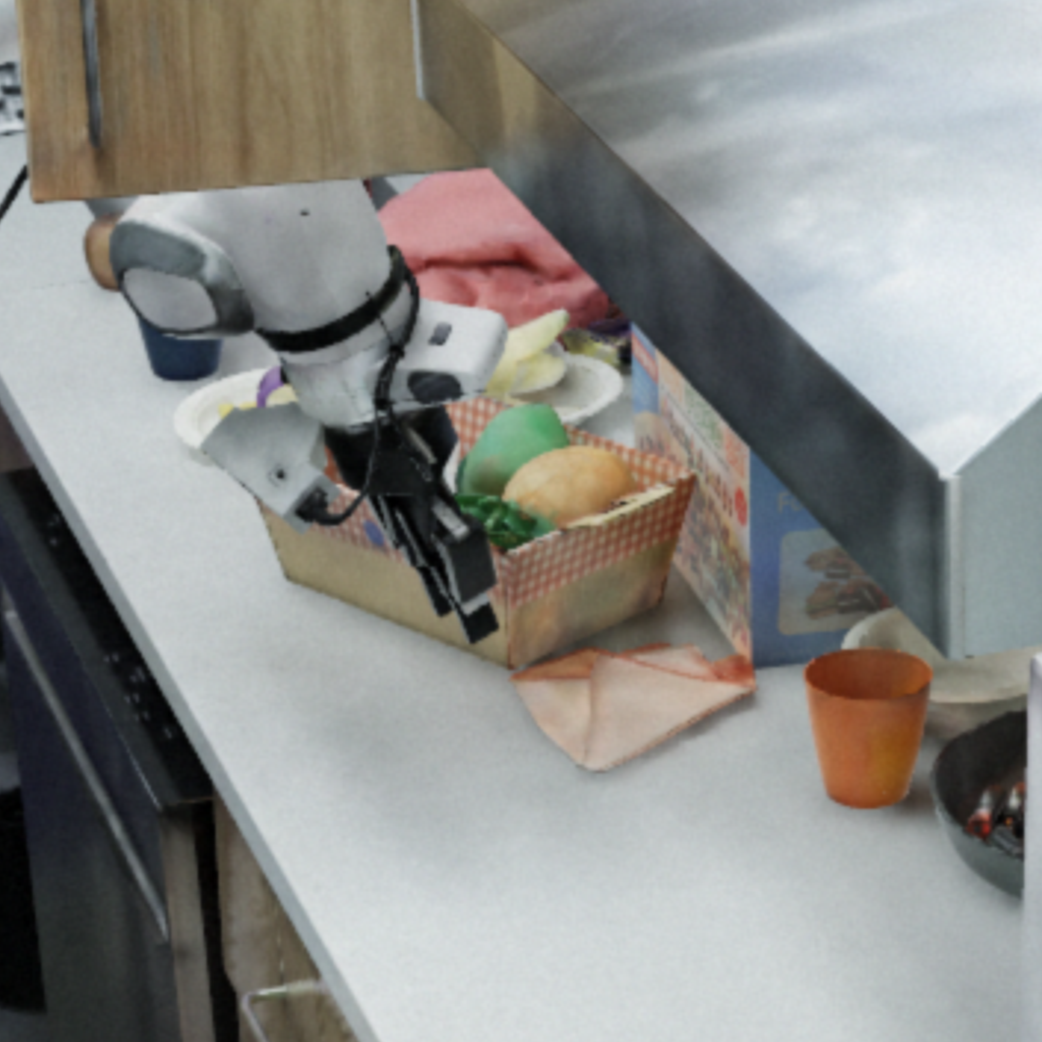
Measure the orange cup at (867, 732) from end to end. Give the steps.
Actual size ≈ 10.2 cm
Edge pixels: (867, 647), (867, 808)
Size in the image = 808 - 647 = 161 px
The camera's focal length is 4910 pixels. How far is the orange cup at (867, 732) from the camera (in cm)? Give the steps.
Depth = focal length × actual size / size in the image = 4910 × 10.2 / 161 = 311.1 cm
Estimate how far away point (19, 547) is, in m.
3.65
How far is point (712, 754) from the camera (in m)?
3.09
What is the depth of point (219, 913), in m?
3.27
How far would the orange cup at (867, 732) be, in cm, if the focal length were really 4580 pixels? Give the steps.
Depth = focal length × actual size / size in the image = 4580 × 10.2 / 161 = 290.2 cm
